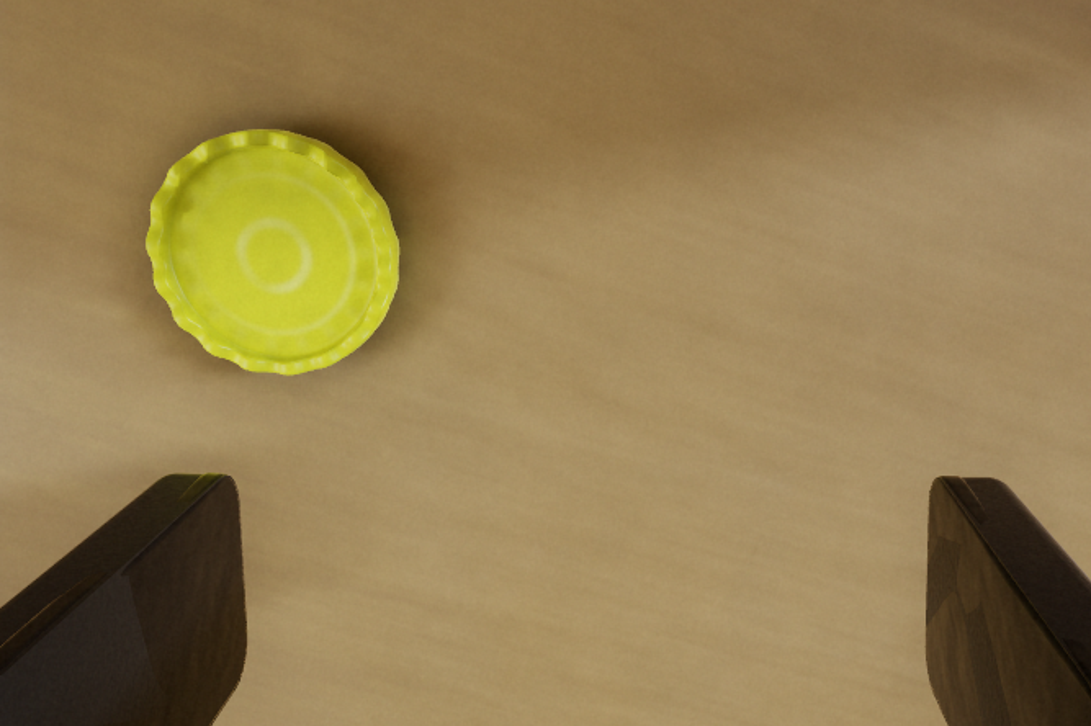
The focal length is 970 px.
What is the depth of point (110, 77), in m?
0.125
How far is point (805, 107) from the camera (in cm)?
12.6
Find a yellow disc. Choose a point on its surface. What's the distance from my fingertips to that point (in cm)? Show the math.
Where the fingertips would meet: pixel (592, 543), depth ~ 9.9 cm
Yellow disc: pixel (269, 259), depth ~ 12.8 cm
Ahead = object depth - fingertip depth = 12.8 - 9.9 = 2.9 cm
Right of the fingertips ~ -4.4 cm
Down from the fingertips ~ -3.4 cm
Distance = sqrt(ahead**2 + right**2 + down**2) = sqrt(2.9**2 + (-4.4)**2 + (-3.4)**2) = 6.3 cm
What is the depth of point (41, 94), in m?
0.126
